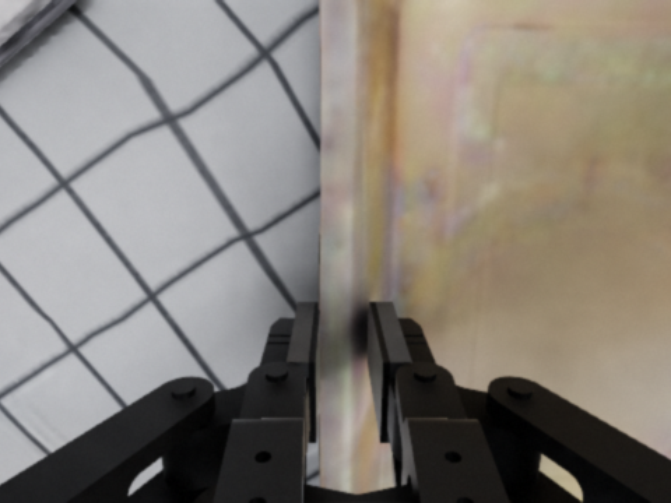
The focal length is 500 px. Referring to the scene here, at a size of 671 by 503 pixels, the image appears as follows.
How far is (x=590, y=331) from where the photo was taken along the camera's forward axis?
0.169 metres

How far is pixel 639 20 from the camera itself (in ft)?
0.454

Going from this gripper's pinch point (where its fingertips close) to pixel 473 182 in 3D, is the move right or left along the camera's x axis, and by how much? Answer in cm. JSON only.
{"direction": "right", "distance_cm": 3.8}

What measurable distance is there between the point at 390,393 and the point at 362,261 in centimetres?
4.2

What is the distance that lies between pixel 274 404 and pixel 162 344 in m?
0.100

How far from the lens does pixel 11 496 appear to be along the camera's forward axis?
74mm

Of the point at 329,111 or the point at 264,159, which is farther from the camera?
the point at 264,159

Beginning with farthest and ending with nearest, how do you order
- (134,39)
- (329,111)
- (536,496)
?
(134,39), (329,111), (536,496)

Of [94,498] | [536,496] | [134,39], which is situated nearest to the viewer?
[94,498]

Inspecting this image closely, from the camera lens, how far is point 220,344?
0.182 metres

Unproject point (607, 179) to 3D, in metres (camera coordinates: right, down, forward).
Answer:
(0.083, -0.022, 0.152)

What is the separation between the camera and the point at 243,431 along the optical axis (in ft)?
0.265

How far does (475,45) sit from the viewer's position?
136 mm

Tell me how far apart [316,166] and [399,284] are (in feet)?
0.151

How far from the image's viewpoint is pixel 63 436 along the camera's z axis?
0.192 meters

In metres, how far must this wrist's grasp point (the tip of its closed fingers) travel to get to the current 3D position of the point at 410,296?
0.028

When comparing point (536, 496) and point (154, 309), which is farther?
point (154, 309)

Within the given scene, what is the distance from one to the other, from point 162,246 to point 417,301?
8.8cm

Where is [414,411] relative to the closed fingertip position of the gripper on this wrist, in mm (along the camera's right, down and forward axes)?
(12, 4, -50)

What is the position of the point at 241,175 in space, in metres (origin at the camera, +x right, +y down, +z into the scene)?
(-0.031, -0.025, 0.162)

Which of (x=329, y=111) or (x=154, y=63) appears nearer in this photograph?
(x=329, y=111)

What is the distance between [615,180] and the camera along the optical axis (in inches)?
6.01

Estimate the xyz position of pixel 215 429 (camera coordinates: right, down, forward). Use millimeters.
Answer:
(-23, 35, 97)

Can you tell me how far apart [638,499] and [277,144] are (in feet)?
0.418

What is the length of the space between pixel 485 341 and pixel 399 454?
0.231 feet

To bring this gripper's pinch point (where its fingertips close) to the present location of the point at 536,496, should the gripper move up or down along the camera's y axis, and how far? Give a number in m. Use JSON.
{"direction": "down", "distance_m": 0.023}

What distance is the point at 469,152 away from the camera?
5.72 inches
